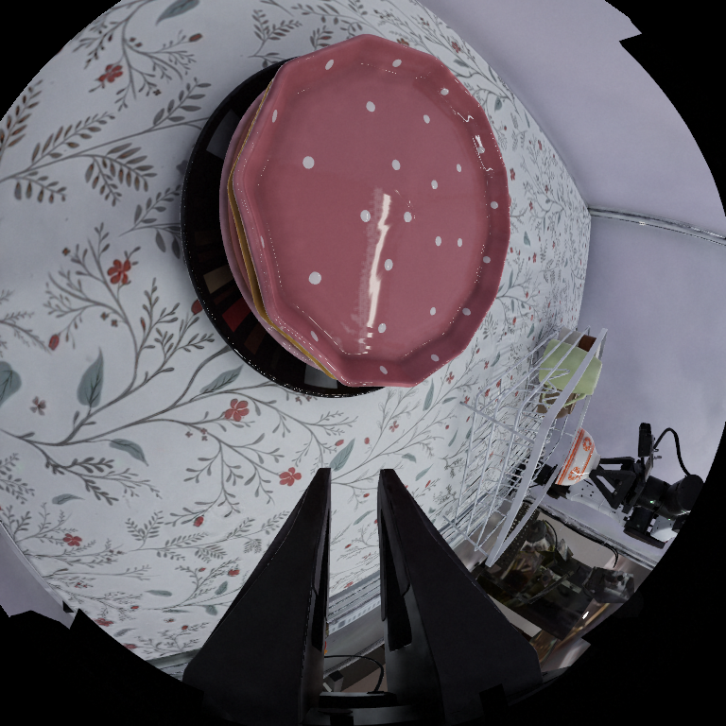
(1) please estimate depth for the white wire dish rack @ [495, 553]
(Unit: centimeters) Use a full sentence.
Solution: The white wire dish rack @ [495, 553] appears at a camera distance of 34.5 cm.
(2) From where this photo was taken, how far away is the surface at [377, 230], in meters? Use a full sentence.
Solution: Relative to the camera, the surface at [377, 230] sits at a depth of 0.139 m.
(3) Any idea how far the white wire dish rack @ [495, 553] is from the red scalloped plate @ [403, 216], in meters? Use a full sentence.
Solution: The segment joining the white wire dish rack @ [495, 553] and the red scalloped plate @ [403, 216] has a length of 0.440 m.
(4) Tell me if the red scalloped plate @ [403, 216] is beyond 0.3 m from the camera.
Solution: nope
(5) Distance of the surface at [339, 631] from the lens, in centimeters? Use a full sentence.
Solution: In camera coordinates, the surface at [339, 631] has a depth of 37.8 cm.
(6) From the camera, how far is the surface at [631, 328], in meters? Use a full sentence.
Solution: The range from the camera to the surface at [631, 328] is 0.639 m.
